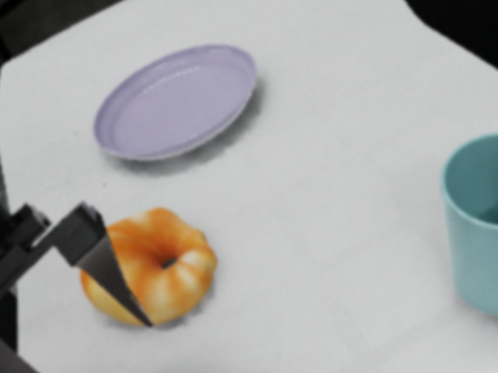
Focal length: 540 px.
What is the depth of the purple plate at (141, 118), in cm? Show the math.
Actual size ~ 19.6 cm
Edge pixels: (98, 142), (255, 63)
Size in pixels = sqrt((255 - 98)**2 + (142 - 63)**2) = 176 px
Depth = focal length * actual size / size in pixels = 540 * 19.6 / 176 = 60.1 cm
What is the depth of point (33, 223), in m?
0.209
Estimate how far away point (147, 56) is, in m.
0.727
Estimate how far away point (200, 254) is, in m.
0.409
